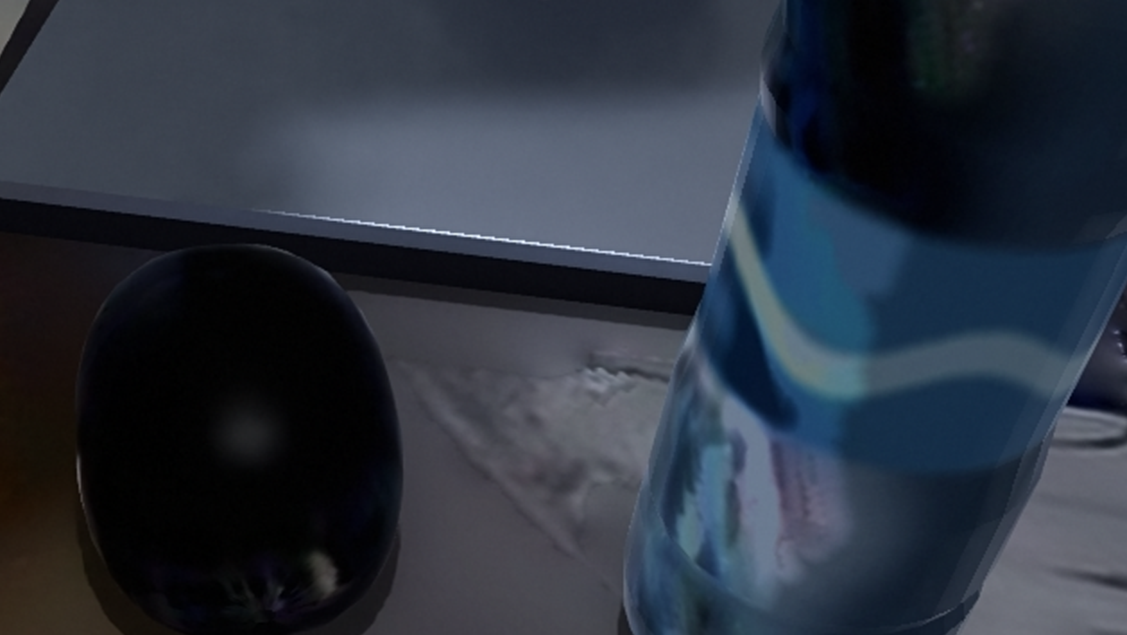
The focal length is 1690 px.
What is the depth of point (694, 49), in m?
0.450
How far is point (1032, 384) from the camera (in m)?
0.238
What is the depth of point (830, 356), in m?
0.239
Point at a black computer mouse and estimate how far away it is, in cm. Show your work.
Pixel: (291, 508)
Opposite edges: (75, 443), (403, 443)
Size in the image = 403 - 75 = 328 px
Actual size ≈ 6.2 cm
Depth = focal length × actual size / size in the image = 1690 × 6.2 / 328 = 31.9 cm
